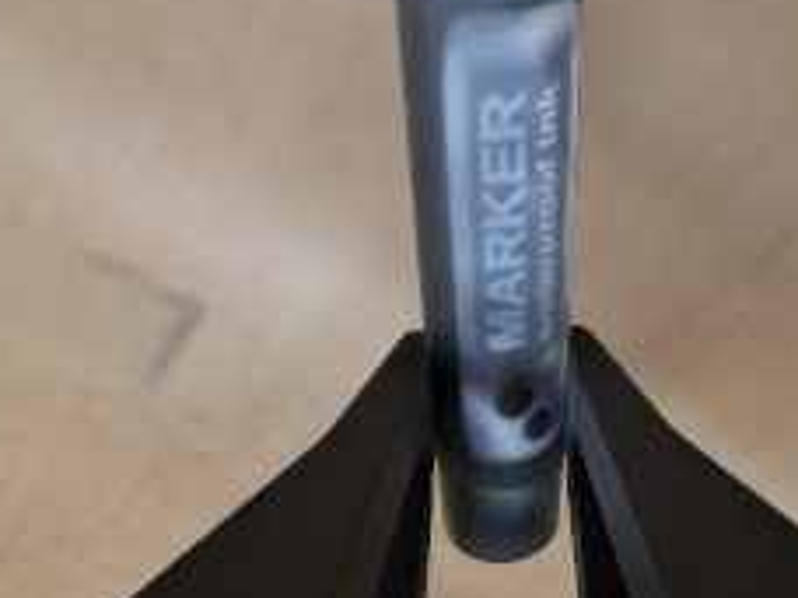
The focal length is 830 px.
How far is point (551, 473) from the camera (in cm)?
11.8
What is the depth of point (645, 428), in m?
0.084
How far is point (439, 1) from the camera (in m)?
0.077
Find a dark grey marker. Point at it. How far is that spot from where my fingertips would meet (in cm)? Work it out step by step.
Where the fingertips would meet: at (497, 360), depth ≈ 12.0 cm
Dark grey marker: at (502, 288), depth ≈ 9.5 cm
Forward = object depth − fingertip depth = 9.5 − 12.0 = -2.5 cm
Right of the fingertips ≈ 0.1 cm
Down from the fingertips ≈ -0.9 cm
Total distance = √(forward² + right² + down²) = √((-2.5)² + 0.1² + (-0.9)²) = 2.7 cm
